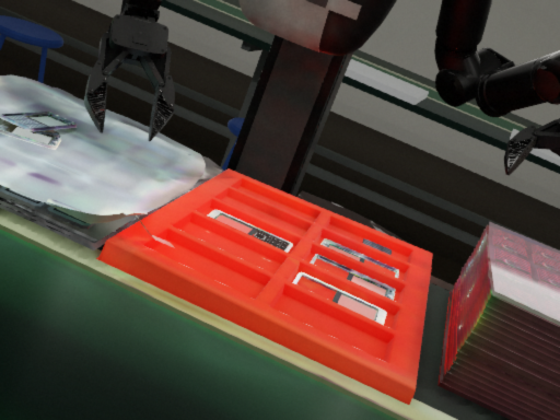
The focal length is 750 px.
Question: In terms of depth, which comes first from the camera: the red tray at (342, 343) or the point at (360, 271)?
Answer: The red tray at (342, 343).

Question: Depth to the point at (48, 111), please. Report lengths in meters.
Answer: 1.19 m.

Question: Depth reading at the point at (26, 86)? Report lengths in meters.
Answer: 1.26 m.

Question: Tell me how far into the scene the point at (173, 211) sits, measured from the camera. Report lengths in meters.
Answer: 1.01 m.

Question: How far apart are the point at (48, 111) and the red tray at (342, 343) in real space, point to point? Report lengths in meters.
Answer: 0.64 m.

Question: what is distance between the point at (26, 86) and the point at (363, 230)
Report lengths in meters.
Answer: 0.61 m.

Question: How far is the point at (373, 240) from where the picture was taken? Report lengths in meters.
Answer: 1.24 m.

Question: What distance separates the point at (373, 240) from the point at (360, 271)? Report lengths in meters.
Answer: 0.17 m.

